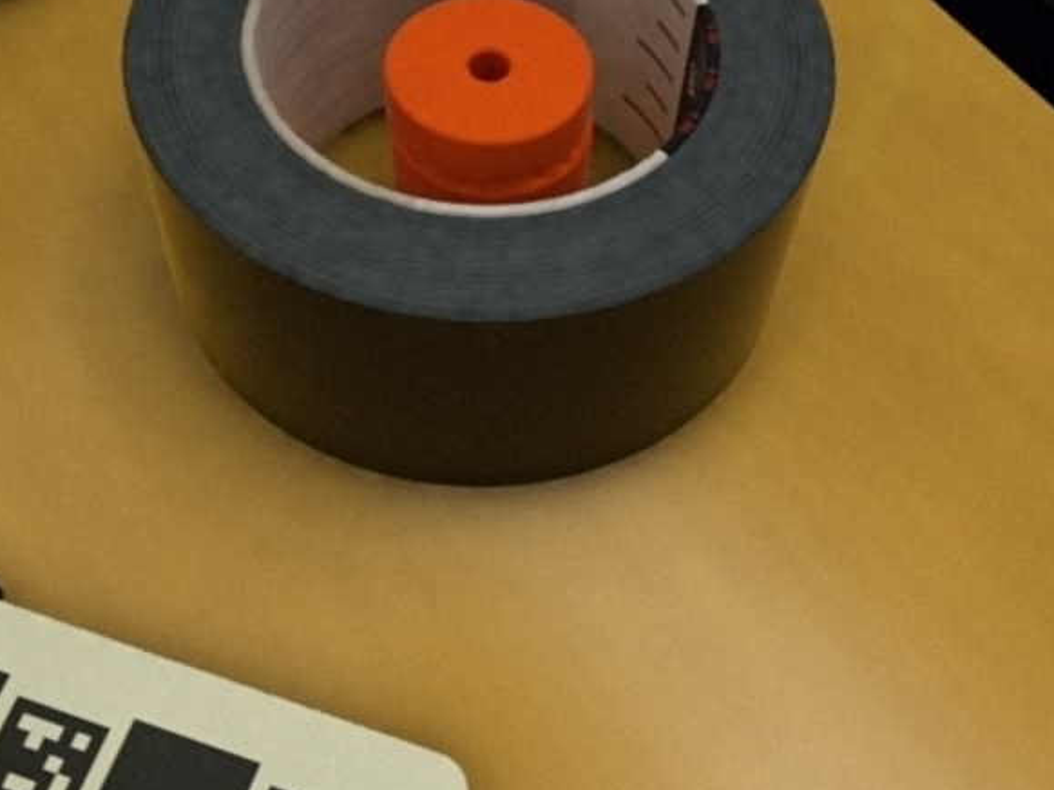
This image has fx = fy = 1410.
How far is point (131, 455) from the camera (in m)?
0.247
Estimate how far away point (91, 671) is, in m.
0.207
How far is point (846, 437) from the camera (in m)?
0.254
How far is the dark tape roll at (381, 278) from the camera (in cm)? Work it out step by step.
Real span ≈ 11.2 cm
Edge pixels: (123, 37), (789, 249)
Span in the image = √((789 - 123)² + (249 - 37)²) = 699 px
Depth = focal length · real span / span in the image = 1410 · 11.2 / 699 = 22.6 cm
